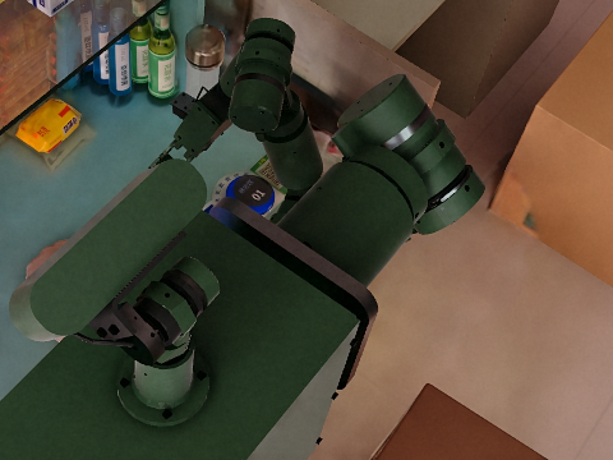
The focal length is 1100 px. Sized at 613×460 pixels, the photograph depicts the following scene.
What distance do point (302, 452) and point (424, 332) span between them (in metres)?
1.366

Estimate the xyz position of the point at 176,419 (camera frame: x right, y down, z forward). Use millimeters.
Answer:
(-99, 144, 840)

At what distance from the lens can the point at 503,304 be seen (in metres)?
2.487

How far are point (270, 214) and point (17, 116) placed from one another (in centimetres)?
47.0

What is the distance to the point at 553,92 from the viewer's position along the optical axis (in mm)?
2339

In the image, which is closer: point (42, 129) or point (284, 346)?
point (284, 346)

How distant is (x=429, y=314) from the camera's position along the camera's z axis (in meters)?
2.447

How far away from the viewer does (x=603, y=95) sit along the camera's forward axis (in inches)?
92.66

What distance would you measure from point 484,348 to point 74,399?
5.503ft

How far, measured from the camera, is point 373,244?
1.046m

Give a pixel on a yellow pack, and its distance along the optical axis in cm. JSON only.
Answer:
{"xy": [49, 116], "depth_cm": 184.2}

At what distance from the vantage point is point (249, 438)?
2.777 feet

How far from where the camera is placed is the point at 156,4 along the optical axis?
1.683m

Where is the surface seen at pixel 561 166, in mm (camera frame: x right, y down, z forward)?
(554, -137, 2388)

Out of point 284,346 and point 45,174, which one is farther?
point 45,174

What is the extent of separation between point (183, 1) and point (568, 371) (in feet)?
3.980

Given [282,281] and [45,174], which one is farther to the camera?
[45,174]

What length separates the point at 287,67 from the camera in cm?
119.4
